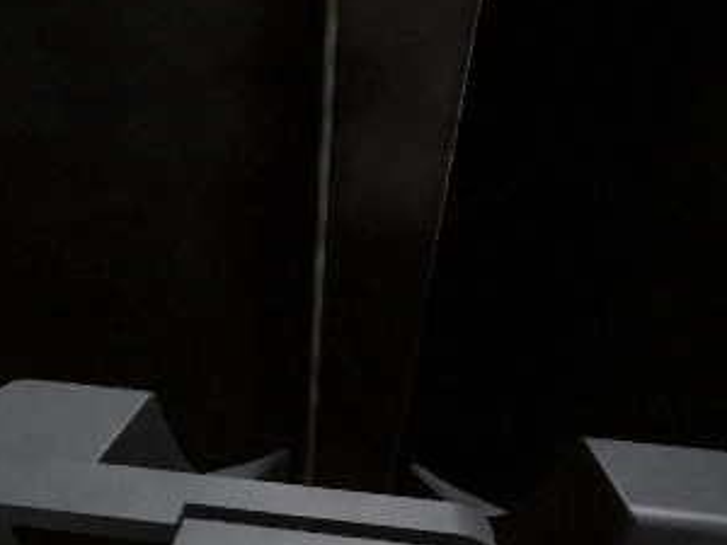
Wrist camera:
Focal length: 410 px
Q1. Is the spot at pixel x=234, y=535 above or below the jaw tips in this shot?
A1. The spot at pixel x=234, y=535 appears below the jaw tips in the shot.

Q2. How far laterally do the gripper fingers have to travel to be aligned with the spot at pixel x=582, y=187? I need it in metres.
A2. Around 0.065 metres right.

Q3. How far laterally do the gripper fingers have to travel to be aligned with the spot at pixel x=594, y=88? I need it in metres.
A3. Around 0.063 metres right.

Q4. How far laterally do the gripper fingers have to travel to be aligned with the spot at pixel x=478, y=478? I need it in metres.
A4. Around 0.054 metres right.

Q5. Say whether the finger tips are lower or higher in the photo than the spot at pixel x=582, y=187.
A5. In the photo, the finger tips appear lower than the spot at pixel x=582, y=187.

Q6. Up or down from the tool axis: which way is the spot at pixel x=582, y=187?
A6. It's up.

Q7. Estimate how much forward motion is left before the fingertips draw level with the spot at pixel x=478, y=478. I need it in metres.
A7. 0.016 metres from the fingertips.

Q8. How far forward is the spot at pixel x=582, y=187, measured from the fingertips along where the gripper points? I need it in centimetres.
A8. It's 1.4 centimetres.

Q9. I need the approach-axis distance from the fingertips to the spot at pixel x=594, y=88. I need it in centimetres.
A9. Roughly 1.7 centimetres ahead of the tips.

